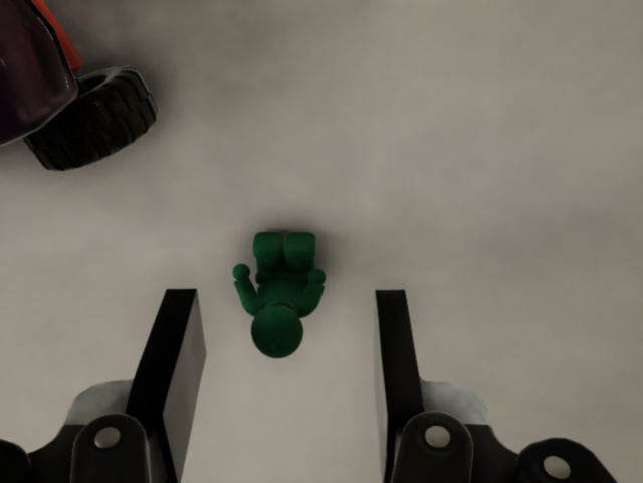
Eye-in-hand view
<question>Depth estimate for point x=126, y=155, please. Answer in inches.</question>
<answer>Around 6 inches.</answer>
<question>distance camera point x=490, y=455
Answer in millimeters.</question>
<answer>The depth is 109 millimeters.</answer>
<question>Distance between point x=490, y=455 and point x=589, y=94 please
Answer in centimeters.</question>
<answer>Looks like 9 centimeters.</answer>
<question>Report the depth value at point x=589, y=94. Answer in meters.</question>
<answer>Somewhere near 0.14 meters.</answer>
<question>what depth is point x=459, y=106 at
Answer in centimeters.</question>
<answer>15 centimeters or so.</answer>
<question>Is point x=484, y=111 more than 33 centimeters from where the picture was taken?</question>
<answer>No</answer>
